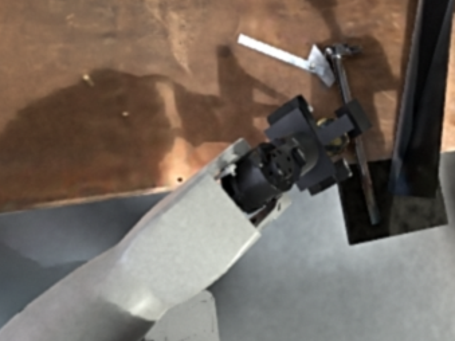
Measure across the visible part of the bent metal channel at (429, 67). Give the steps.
Physical size ≈ 6.9 cm
Endpoints: (408, 65), (448, 69)
Apparent size = √((448 - 408)² + (69 - 65)²) = 40 px
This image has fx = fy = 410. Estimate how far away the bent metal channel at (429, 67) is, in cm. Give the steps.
Distance from the camera = focal length · physical size / apparent size = 410 · 6.9 / 40 = 70.7 cm
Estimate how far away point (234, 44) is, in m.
0.640
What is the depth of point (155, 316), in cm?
41.0
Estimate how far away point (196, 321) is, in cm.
123.5
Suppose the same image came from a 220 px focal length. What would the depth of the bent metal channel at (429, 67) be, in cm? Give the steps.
Distance from the camera = focal length · physical size / apparent size = 220 · 6.9 / 40 = 38.0 cm
